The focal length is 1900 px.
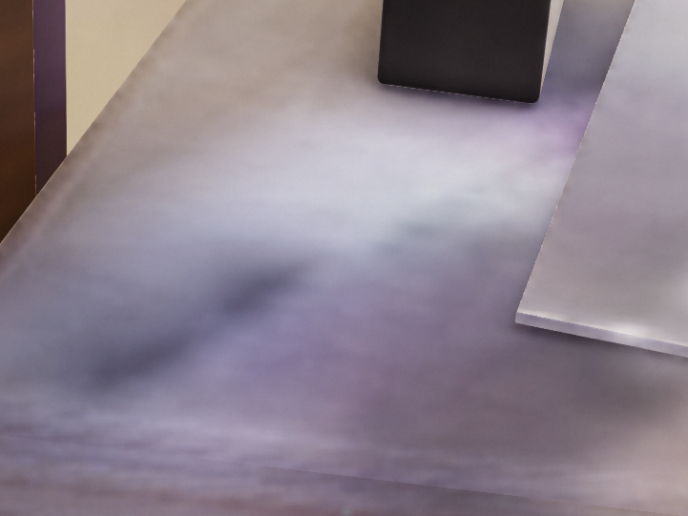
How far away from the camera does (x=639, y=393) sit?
365mm

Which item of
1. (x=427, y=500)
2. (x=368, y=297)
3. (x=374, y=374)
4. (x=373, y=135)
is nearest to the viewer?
(x=427, y=500)

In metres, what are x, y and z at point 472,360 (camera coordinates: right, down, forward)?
(0.025, 0.020, 0.372)

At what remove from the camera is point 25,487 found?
1.132 ft

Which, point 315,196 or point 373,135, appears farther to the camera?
point 373,135

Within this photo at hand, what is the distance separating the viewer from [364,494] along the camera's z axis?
1.112 ft

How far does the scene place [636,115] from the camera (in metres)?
0.475

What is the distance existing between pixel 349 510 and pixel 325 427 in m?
0.017

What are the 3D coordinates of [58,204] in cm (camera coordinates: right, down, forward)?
(-6.3, -1.2, 42.0)

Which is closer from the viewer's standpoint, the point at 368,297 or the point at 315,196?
the point at 368,297

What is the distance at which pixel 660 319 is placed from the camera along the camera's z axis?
1.262ft

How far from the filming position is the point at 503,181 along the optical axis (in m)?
0.444

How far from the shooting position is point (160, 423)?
13.64 inches

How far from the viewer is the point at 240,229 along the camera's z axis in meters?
0.415

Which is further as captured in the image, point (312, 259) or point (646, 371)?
point (312, 259)

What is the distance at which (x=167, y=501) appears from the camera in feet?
1.125

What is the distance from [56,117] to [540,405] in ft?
0.618

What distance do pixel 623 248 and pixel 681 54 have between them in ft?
0.389

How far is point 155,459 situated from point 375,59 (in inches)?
7.47

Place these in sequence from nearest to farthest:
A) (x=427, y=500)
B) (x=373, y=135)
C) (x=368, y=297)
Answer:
(x=427, y=500), (x=368, y=297), (x=373, y=135)

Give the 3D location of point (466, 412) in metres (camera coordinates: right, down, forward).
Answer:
(0.023, 0.029, 0.355)

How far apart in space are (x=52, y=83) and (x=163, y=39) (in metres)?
0.037

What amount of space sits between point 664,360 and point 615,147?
0.093m
